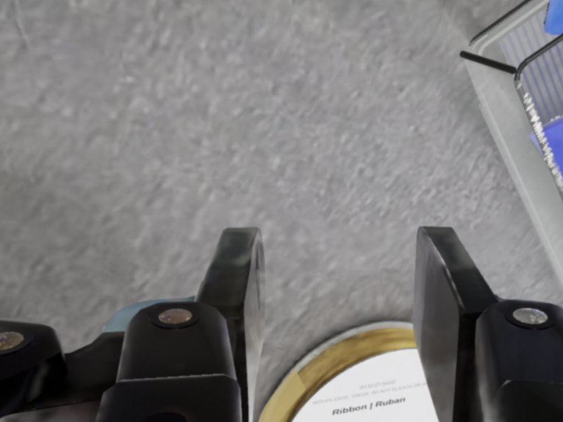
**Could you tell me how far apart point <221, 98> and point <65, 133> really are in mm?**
It comes to 52 millimeters.

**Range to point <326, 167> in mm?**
Depth: 267 millimeters.

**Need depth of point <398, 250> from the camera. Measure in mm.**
Close to 295 millimeters.

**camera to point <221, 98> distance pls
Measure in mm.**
The depth is 243 millimeters.

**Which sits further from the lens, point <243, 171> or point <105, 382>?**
Point <243, 171> is deeper.

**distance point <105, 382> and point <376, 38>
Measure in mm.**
192 millimeters

